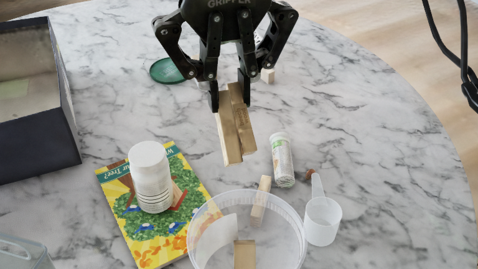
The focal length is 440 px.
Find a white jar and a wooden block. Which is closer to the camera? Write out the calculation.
White jar: pixel (154, 196), depth ≈ 57.1 cm
Wooden block: pixel (246, 261), depth ≈ 49.5 cm
Compare the depths: 49.5 < 57.1
Answer: wooden block
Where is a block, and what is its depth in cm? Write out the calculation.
Position in the image: (243, 115)
Edges: (231, 82), (250, 154)
Span in pixels = √((250 − 231)² + (154 − 82)²) = 74 px
Actual span ≈ 7.6 cm
Distance = focal length × actual span ÷ span in pixels = 440 × 7.6 ÷ 74 = 45.2 cm
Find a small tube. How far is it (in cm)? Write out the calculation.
Position in the image: (282, 165)
Edges: (279, 140), (285, 188)
Span in pixels = √((285 − 279)² + (188 − 140)²) = 48 px
Actual span ≈ 7.6 cm
Distance = focal length × actual span ÷ span in pixels = 440 × 7.6 ÷ 48 = 69.7 cm
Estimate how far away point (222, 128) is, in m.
0.435
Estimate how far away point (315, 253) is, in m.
0.567
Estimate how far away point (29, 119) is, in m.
0.586
